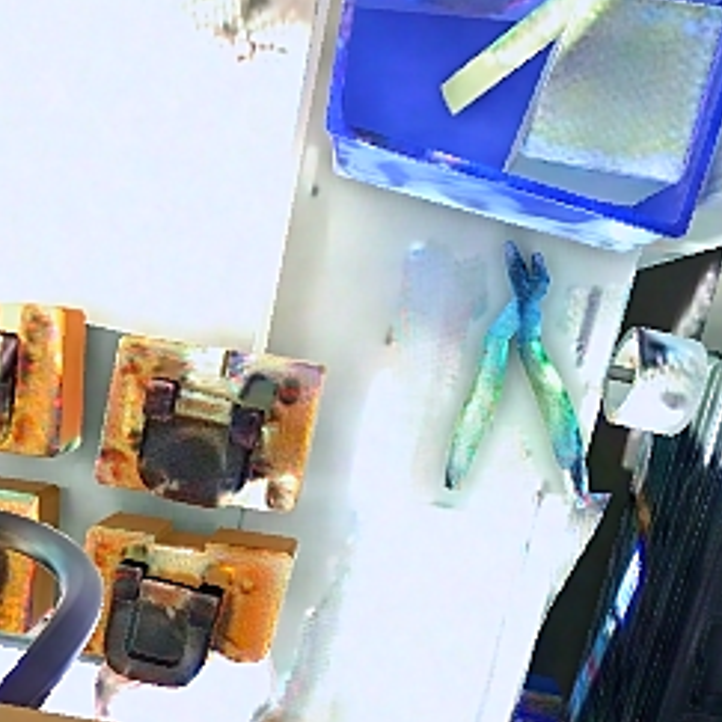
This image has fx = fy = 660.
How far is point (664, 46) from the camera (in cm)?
25.6
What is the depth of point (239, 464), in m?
0.276
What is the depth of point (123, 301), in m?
0.301
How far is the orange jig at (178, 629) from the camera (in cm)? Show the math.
Physical span ~ 6.7 cm
Edge pixels: (170, 688), (193, 535)
Apparent span = sqrt((193 - 170)**2 + (688 - 535)**2) = 155 px
Depth = focal length * physical span / apparent span = 660 * 6.7 / 155 = 28.5 cm
